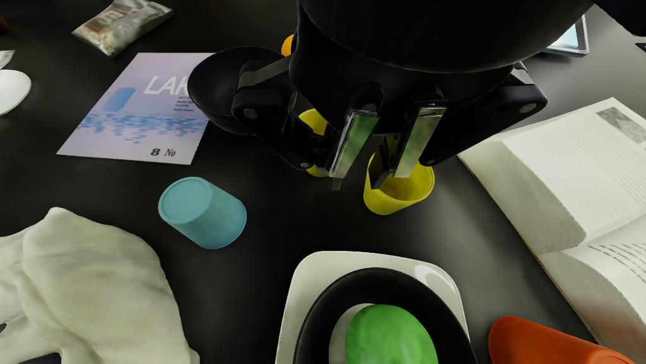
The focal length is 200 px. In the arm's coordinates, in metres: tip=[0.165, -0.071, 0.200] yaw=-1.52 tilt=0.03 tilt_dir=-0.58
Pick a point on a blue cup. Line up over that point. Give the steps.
Blue cup: at (216, 213)
Going straight down, the gripper lands at: (339, 220)
Offset right in the picture ≈ -0.146 m
Offset up in the picture ≈ -0.008 m, ignoring height (the point only appears above the landing spot because of the viewpoint)
Picture right, in the arm's axes = (cos(yaw), sin(yaw)) = (cos(-1.52), sin(-1.52)) = (0.051, -0.999)
Picture up, in the arm's axes = (-sin(yaw), cos(yaw)) = (0.999, 0.051)
Move = offset right × picture right + offset up × picture up = -0.146 × (0.051, -0.999) + (-0.008) × (0.999, 0.051) = (-0.015, 0.145) m
Target = tip + move = (0.165, -0.071) + (-0.015, 0.145) = (0.150, 0.074) m
Length of the move = √((-0.015)² + 0.145²) = 0.146 m
Already lined up (within 0.02 m)? 0.146 ≥ 0.02, so no
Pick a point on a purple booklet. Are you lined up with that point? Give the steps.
Purple booklet: at (164, 111)
Going straight down, the gripper lands at: (339, 220)
Offset right in the picture ≈ -0.317 m
Offset up in the picture ≈ 0.216 m
Picture right, in the arm's axes = (cos(yaw), sin(yaw)) = (cos(-1.52), sin(-1.52)) = (0.051, -0.999)
Picture up, in the arm's axes = (-sin(yaw), cos(yaw)) = (0.999, 0.051)
Move = offset right × picture right + offset up × picture up = -0.317 × (0.051, -0.999) + 0.216 × (0.999, 0.051) = (0.200, 0.328) m
Target = tip + move = (0.165, -0.071) + (0.200, 0.328) = (0.365, 0.257) m
Length of the move = √(0.200² + 0.328²) = 0.384 m
Lined up (within 0.02 m)? 0.384 ≥ 0.02, so no
